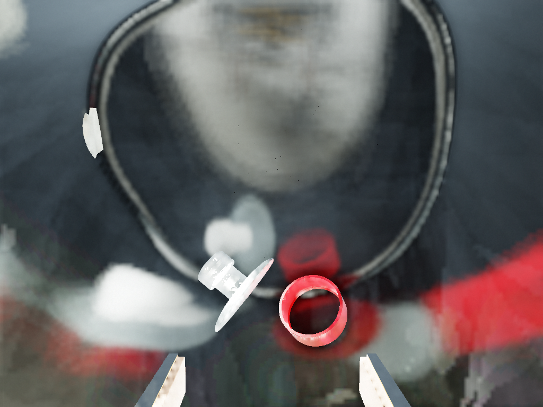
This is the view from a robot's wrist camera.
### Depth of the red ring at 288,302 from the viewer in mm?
330mm.

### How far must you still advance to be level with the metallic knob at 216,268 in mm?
135mm.

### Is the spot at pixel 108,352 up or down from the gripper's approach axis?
Down.

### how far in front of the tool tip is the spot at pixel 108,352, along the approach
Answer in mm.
73mm.

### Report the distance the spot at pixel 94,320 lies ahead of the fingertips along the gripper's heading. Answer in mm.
68mm.

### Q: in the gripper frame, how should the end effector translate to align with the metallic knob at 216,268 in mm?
Left: 42mm, up: 7mm.

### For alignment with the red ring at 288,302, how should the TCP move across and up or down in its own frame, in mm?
Right: 14mm, down: 34mm.

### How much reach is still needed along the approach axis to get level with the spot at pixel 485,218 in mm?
61mm.

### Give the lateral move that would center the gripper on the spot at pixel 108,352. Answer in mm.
Left: 98mm.

